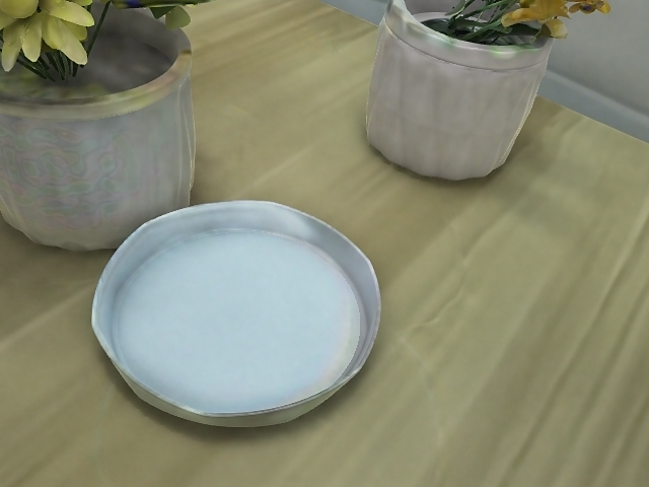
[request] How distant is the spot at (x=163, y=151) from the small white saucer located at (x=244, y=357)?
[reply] about 9.0 centimeters
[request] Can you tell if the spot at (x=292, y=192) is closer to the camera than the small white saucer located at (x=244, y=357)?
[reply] no
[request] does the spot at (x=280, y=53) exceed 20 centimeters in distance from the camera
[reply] yes
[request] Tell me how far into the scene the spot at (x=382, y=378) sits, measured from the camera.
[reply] about 23.4 centimeters
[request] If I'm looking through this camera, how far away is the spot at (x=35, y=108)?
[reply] about 21.1 centimeters
